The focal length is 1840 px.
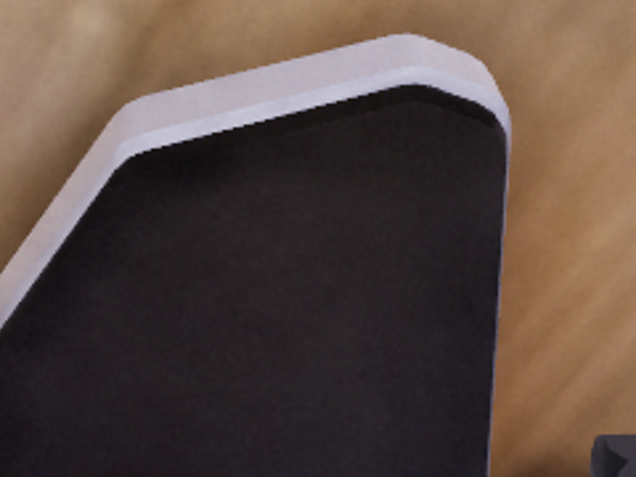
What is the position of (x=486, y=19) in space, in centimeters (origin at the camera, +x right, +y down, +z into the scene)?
(1.8, -2.4, 20.0)

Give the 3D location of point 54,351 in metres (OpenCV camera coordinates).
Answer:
(-0.026, 0.011, 0.182)

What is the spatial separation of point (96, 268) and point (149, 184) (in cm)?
1.0

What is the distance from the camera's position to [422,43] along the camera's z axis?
0.608 ft

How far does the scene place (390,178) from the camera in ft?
0.587

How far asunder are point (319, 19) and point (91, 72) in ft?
0.083

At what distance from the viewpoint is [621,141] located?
207 mm

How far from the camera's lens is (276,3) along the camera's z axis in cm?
19.8

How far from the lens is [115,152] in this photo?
0.178 metres

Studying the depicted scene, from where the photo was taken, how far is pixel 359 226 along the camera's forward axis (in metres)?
0.181

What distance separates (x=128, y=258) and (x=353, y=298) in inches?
0.91

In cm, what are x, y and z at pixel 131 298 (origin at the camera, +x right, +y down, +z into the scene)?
(-1.8, 0.6, 18.0)

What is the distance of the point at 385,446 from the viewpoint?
0.631ft

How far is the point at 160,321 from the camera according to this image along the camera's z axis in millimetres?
182

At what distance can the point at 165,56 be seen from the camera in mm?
199

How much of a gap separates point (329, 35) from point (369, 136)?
0.087 ft

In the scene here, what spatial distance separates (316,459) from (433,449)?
0.48 inches
